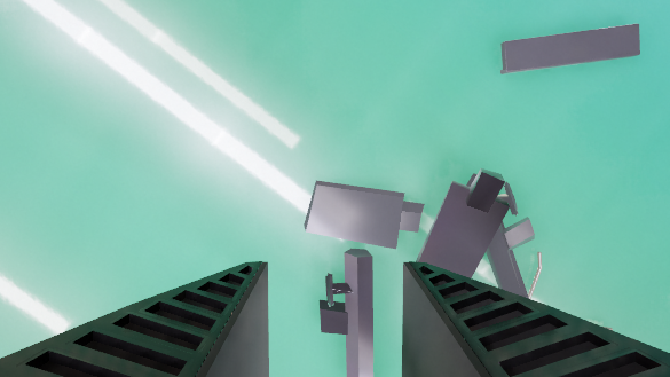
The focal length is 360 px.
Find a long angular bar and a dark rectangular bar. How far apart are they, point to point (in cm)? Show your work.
Long angular bar: at (361, 356), depth ~ 11.1 cm
Dark rectangular bar: at (604, 47), depth ~ 10.5 cm
Offset in the image plane ~ 11.5 cm
Depth offset = 11.1 - 10.5 = 0.6 cm
Total distance = sqrt(offset in the image plane**2 + depth offset**2) = sqrt(11.5**2 + 0.6**2) = 11.5 cm
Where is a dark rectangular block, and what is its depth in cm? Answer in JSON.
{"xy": [472, 209], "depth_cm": 10.3}
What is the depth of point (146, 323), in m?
0.050
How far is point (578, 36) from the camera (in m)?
0.105
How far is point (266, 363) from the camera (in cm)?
7.3
